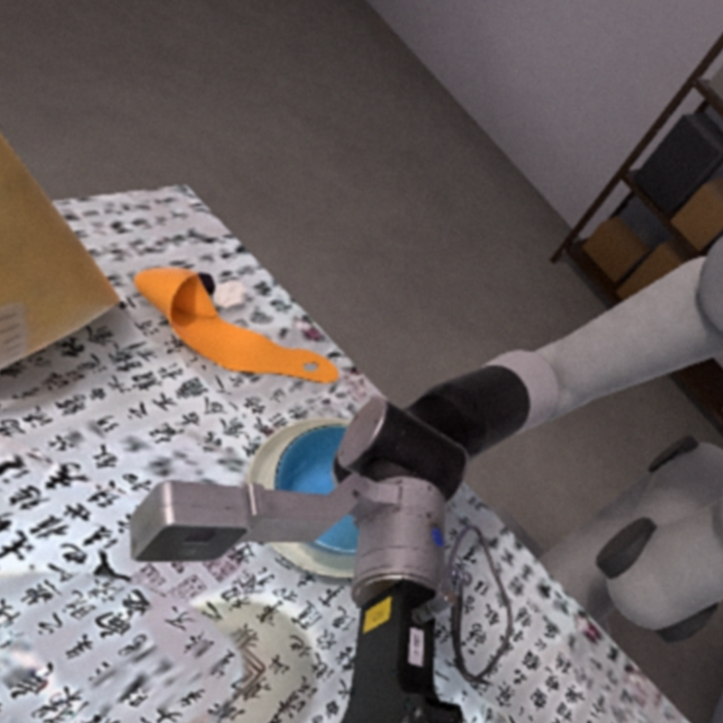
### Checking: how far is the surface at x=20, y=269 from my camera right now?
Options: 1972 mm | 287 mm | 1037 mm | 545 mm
545 mm

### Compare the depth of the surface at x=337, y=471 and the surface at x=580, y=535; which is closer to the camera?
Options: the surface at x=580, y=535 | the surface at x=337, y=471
the surface at x=337, y=471

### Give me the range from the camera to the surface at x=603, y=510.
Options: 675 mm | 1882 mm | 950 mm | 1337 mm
950 mm

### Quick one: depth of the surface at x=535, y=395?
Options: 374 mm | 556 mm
556 mm

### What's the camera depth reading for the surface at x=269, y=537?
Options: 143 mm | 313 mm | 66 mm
313 mm

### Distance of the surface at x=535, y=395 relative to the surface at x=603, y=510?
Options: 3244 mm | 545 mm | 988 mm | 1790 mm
545 mm

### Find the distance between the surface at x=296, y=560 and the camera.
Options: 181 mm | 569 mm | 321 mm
569 mm

